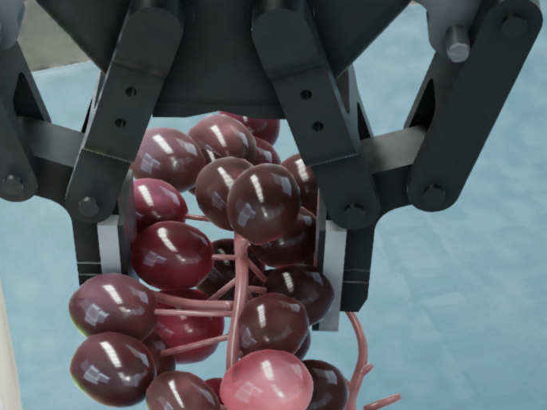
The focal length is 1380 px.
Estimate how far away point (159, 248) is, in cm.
34.6
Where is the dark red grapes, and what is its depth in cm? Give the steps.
Location: (148, 320)
Edges: (71, 375), (324, 276)
Size in the image = √((324 − 71)² + (375 − 276)²) = 272 px
Physical size ≈ 6.7 cm
Depth = focal length × physical size ÷ size in the image = 1380 × 6.7 ÷ 272 = 34.0 cm
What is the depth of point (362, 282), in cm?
34.9
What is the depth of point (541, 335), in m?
0.645
